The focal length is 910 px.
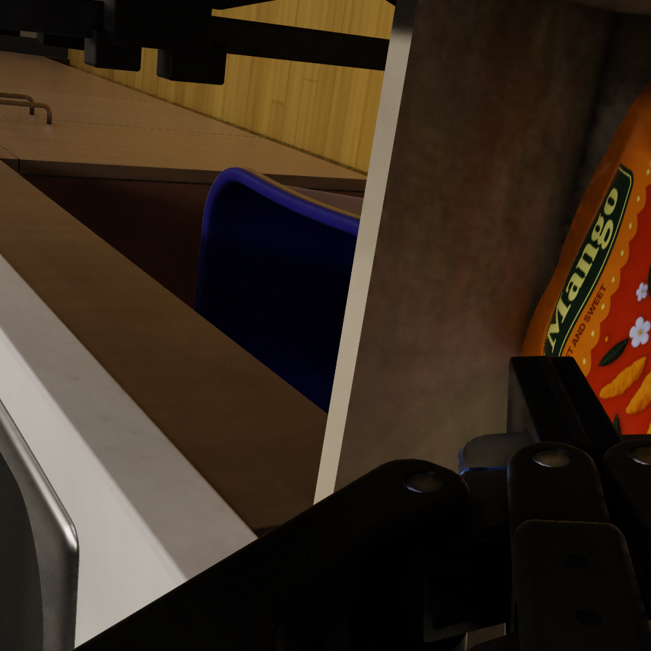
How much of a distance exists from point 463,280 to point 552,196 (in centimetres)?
5.1

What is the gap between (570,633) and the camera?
3.23 inches

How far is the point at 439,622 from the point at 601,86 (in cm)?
28.6

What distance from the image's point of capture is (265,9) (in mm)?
1966

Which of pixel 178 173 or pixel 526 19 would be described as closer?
pixel 526 19

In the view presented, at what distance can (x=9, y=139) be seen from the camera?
1.325 metres

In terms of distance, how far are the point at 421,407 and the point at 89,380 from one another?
18.1cm

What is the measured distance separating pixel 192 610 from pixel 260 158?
1.469 m

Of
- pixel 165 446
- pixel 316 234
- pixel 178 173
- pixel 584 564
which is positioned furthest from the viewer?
pixel 178 173

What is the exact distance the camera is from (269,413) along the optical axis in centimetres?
53.1

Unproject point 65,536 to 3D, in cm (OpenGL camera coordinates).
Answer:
(-11.6, -9.5, -40.5)

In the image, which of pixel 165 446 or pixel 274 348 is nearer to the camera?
pixel 165 446

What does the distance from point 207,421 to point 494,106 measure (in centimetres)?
25.5

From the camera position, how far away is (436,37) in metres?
0.308

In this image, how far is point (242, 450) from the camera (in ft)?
1.574

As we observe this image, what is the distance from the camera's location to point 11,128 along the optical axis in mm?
1428

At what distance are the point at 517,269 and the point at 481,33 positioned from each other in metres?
0.096

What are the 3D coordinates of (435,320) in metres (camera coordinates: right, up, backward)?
(0.043, 0.002, -0.352)

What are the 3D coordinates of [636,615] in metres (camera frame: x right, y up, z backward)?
(0.029, -0.027, -0.084)

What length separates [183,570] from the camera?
0.312 meters

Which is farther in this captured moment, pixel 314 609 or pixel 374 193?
pixel 374 193

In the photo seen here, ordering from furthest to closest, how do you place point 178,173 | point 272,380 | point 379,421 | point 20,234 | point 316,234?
point 178,173, point 316,234, point 20,234, point 272,380, point 379,421

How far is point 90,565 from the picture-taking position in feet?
1.278
